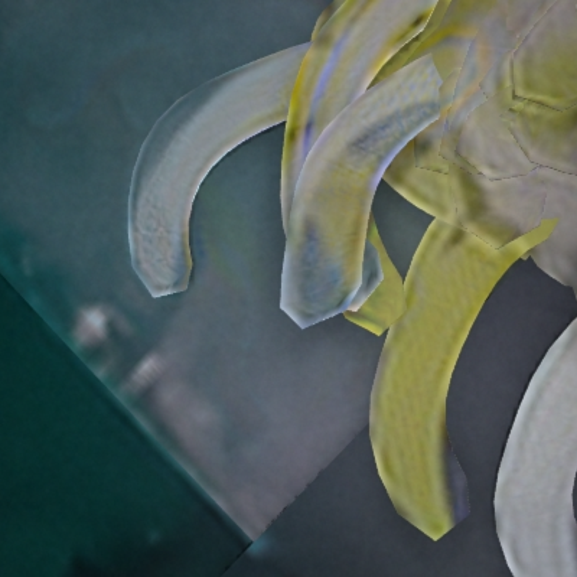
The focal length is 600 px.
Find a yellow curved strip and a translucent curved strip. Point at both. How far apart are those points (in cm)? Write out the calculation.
Yellow curved strip: pixel (457, 266), depth ≈ 11.9 cm
Translucent curved strip: pixel (320, 283), depth ≈ 11.5 cm
Gap in the image plane ≈ 2.7 cm
Depth gap = 11.9 - 11.5 = 0.4 cm
Straight-line distance = sqrt(gap in the image plane^2 + depth gap^2) = sqrt(2.7^2 + 0.4^2) = 2.7 cm
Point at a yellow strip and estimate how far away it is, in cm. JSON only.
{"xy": [382, 312], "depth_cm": 11.7}
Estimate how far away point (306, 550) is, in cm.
11.9
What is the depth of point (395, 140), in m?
0.120
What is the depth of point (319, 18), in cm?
13.1
